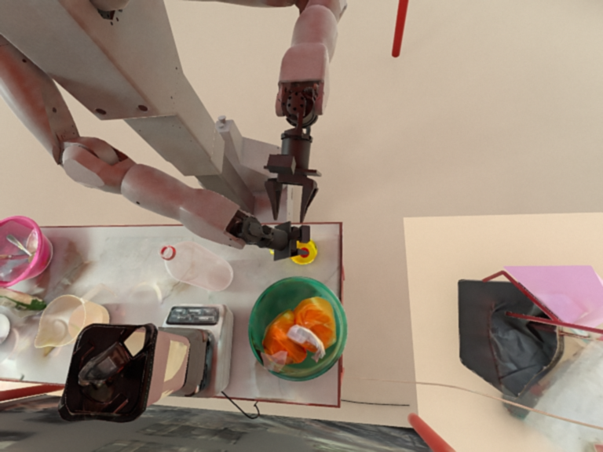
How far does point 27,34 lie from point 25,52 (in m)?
0.060

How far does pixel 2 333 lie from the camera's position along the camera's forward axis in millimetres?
1085

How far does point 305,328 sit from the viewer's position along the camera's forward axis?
0.885 m

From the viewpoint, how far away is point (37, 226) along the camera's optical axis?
1106 millimetres

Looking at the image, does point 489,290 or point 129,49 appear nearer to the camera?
point 129,49

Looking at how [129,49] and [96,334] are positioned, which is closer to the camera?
[96,334]

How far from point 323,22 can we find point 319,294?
69.6 centimetres

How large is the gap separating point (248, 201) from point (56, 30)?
1181 millimetres

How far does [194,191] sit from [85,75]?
352 mm

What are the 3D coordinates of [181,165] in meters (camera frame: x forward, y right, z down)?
(1.298, -0.458, -0.233)

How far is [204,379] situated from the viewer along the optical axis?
0.812m

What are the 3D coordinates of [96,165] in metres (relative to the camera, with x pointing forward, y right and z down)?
(0.810, -0.489, -0.145)

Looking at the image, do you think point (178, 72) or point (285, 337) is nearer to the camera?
point (285, 337)

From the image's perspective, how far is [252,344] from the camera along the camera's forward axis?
0.887m

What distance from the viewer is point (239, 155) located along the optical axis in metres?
1.714

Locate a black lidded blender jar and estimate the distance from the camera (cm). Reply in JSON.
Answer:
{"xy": [168, 353], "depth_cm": 68.3}

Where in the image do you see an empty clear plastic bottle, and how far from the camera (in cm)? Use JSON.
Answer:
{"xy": [214, 278], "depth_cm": 92.1}

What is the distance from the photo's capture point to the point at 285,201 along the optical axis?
1885 millimetres

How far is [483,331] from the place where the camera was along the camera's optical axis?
1692mm
